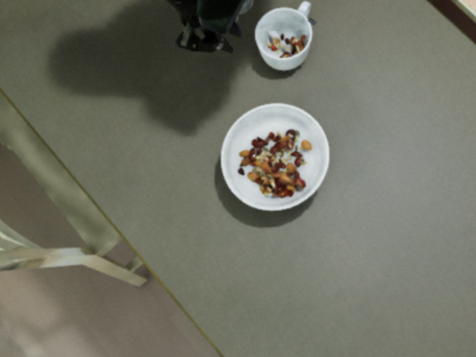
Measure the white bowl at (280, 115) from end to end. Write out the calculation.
True size ≈ 16.4 cm
Edges: (220, 156), (329, 156)
Size in pixels = 329 - 220 = 109 px
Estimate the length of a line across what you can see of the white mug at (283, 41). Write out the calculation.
True size ≈ 10.0 cm
Edges: (282, 8), (285, 70)
Size in pixels = √((285 - 282)² + (70 - 8)²) = 62 px
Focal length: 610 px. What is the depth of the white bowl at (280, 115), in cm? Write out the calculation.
Depth = focal length · true size / size in pixels = 610 · 16.4 / 109 = 91.8 cm
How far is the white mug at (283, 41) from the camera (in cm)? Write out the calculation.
Depth = focal length · true size / size in pixels = 610 · 10.0 / 62 = 98.4 cm
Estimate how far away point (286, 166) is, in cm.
96.2
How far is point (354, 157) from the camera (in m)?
0.986
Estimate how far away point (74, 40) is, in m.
1.048
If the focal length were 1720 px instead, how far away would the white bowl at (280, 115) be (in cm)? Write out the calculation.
Depth = focal length · true size / size in pixels = 1720 · 16.4 / 109 = 258.8 cm
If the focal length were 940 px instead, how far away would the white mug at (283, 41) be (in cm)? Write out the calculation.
Depth = focal length · true size / size in pixels = 940 · 10.0 / 62 = 151.6 cm
